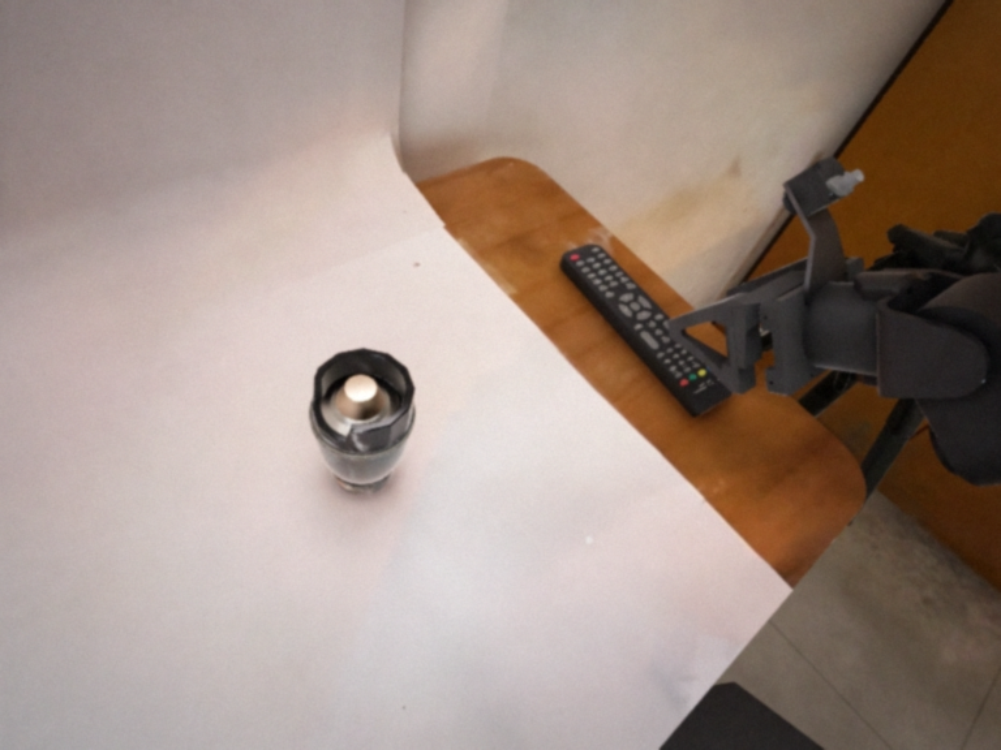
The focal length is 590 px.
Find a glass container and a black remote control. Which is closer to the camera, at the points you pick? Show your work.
Glass container: at (379, 452), depth ≈ 34.0 cm
Black remote control: at (670, 366), depth ≈ 50.2 cm
Comparison: 34.0 < 50.2
Closer to the camera: glass container
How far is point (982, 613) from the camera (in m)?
1.275
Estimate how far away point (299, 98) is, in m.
0.464
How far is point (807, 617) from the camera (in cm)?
119.4
